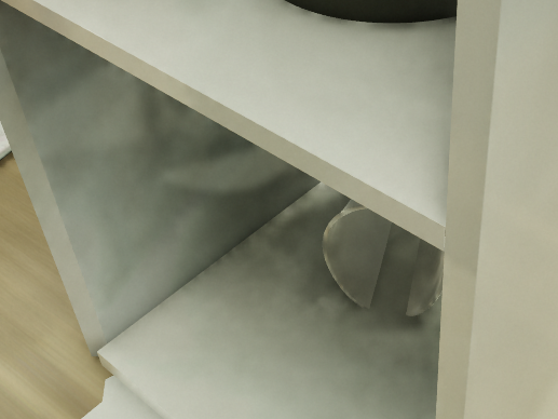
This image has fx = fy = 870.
Next, the distance between the spot at (474, 337) and the spot at (263, 229). (Unit: cm) Answer: Approximately 42.0 cm
How far is the spot at (545, 12) from where the picture was taken, in cm? Answer: Approximately 21.2 cm
How far is the spot at (263, 229) from where the picture was taken, in cm? Answer: Approximately 68.9 cm
How far is the spot at (100, 207) from where the picture was taken, in cm? Answer: Approximately 55.8 cm
How far would I have to move to get from the spot at (41, 219) to the spot at (545, 12) in a straight line, in cm? Answer: Approximately 39.5 cm
Depth comparison between the spot at (41, 219) and the spot at (474, 337): which is farther? Answer: The spot at (41, 219)
What's the z-distance of the spot at (213, 308) from the camera, in cm? Answer: Approximately 63.5 cm
